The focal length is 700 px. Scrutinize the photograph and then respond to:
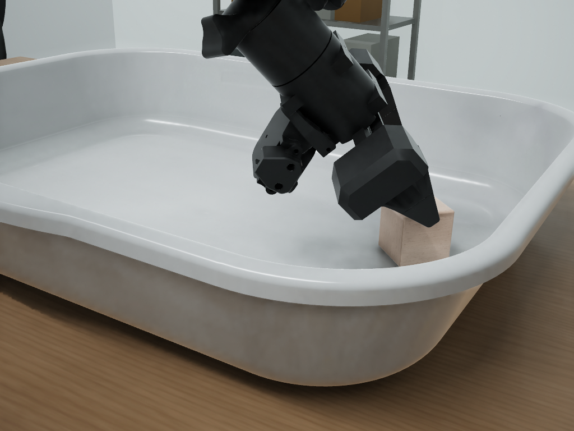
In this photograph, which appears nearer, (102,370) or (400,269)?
(400,269)

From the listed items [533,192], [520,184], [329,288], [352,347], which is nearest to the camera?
[329,288]

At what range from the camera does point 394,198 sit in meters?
0.506

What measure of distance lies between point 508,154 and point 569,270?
0.165 meters

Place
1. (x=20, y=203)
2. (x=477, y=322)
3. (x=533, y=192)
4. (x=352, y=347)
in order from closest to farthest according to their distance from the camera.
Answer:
(x=352, y=347)
(x=20, y=203)
(x=533, y=192)
(x=477, y=322)

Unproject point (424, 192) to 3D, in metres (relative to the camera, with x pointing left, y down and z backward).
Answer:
(-0.099, -0.017, -0.504)

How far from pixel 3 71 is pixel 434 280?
2.027 feet

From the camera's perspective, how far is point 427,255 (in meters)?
0.572

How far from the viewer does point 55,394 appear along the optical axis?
416 millimetres

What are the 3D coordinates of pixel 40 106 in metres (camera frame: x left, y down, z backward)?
(0.290, -0.128, -0.821)

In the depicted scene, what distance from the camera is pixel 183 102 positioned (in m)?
0.911

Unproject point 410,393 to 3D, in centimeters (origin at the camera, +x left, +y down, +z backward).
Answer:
(-7.5, 10.8, -42.4)

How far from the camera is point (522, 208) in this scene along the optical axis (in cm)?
42.5

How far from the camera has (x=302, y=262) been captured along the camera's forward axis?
0.576m

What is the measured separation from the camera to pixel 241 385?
1.404 ft

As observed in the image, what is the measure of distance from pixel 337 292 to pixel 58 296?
0.817 ft

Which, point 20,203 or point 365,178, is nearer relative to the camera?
point 20,203

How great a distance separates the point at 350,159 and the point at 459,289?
0.148 meters

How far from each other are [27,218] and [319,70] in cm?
21.3

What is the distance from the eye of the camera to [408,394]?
423 mm

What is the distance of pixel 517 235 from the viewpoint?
1.283 ft

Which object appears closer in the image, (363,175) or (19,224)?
(19,224)

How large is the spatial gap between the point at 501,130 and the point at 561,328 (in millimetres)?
270
